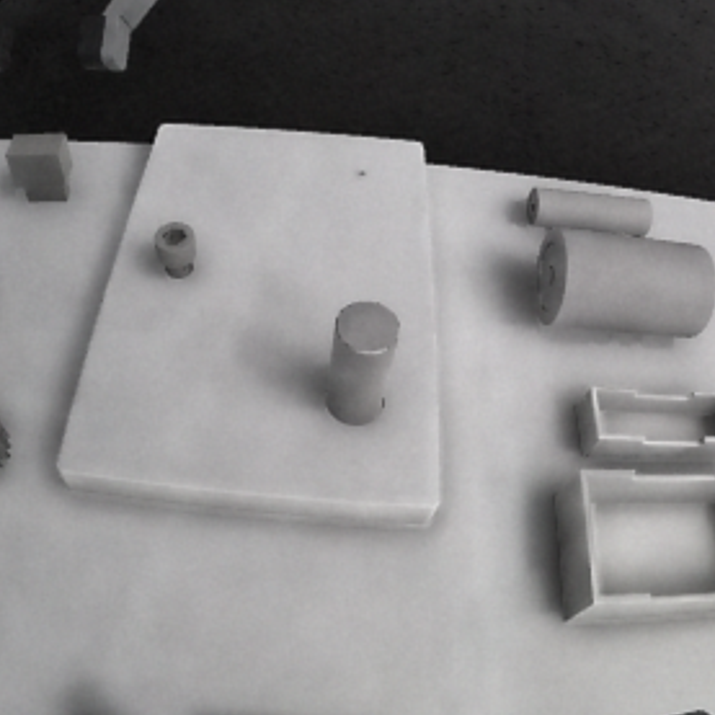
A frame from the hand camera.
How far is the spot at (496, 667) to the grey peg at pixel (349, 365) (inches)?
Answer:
3.6 inches
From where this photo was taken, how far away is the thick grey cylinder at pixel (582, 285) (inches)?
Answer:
8.5 inches
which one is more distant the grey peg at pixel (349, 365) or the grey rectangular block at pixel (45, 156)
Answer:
the grey rectangular block
